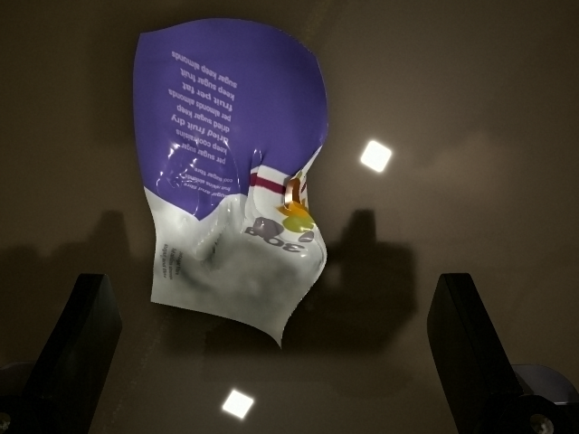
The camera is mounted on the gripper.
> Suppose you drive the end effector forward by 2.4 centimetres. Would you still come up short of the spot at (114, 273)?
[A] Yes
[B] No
A
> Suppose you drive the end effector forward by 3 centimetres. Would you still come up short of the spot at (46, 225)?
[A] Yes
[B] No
A
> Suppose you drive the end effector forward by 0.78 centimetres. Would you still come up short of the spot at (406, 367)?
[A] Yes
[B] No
A
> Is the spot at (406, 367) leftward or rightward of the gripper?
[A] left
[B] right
B
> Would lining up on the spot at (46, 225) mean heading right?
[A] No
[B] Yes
A
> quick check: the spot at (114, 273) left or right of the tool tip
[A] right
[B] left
B
